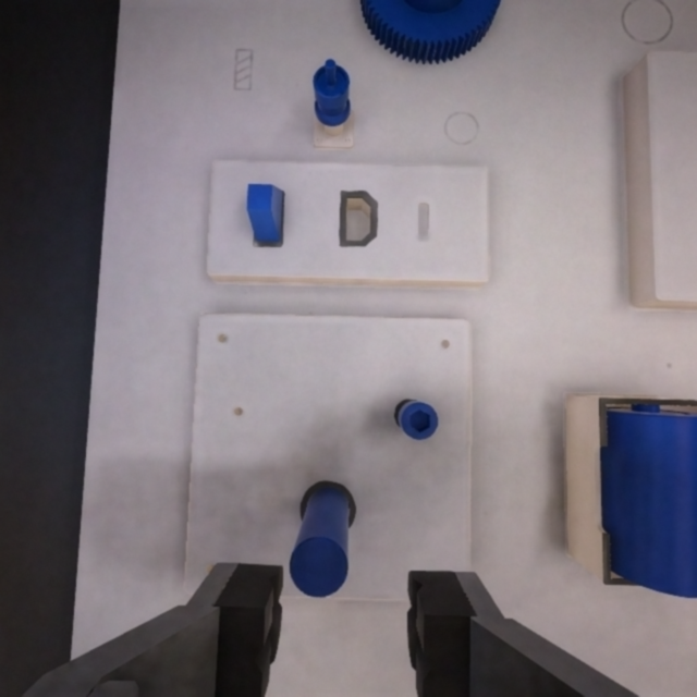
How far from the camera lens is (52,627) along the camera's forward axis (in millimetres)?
148

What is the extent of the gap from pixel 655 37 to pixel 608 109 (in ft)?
0.136

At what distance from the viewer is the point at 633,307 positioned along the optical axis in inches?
5.87

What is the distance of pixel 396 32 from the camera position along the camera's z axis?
0.149m

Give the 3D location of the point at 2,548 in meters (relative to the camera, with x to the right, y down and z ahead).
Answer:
(-0.150, 0.087, 0.150)

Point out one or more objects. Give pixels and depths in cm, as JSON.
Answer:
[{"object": "blue block", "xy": [265, 203], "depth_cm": 12.7}, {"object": "small blue bolt", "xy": [417, 416], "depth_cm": 12.4}, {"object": "blue stepped cylinder", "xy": [327, 90], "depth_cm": 13.0}]

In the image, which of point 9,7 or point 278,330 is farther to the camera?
point 9,7

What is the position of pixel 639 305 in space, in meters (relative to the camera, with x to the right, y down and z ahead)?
(0.123, -0.018, 0.146)

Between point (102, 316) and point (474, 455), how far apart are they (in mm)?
170

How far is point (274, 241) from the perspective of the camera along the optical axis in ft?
0.468

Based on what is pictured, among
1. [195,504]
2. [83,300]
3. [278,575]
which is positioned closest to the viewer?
[278,575]

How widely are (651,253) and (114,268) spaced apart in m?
0.224

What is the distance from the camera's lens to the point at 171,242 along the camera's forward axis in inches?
5.99

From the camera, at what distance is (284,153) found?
15.5 centimetres

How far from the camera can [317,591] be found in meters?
0.094

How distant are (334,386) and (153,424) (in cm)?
8.0

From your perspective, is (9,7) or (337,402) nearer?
(337,402)

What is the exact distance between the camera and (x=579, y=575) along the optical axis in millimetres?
142
